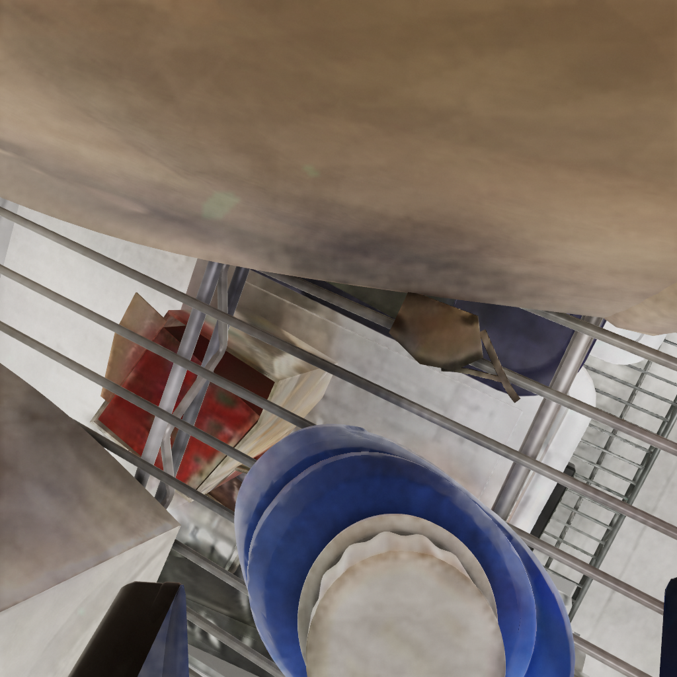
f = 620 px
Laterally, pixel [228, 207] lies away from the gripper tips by 3 cm left.
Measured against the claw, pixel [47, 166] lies left.
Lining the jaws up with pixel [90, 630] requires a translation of 8 cm left and 6 cm down.
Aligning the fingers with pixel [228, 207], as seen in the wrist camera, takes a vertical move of 6 cm up.
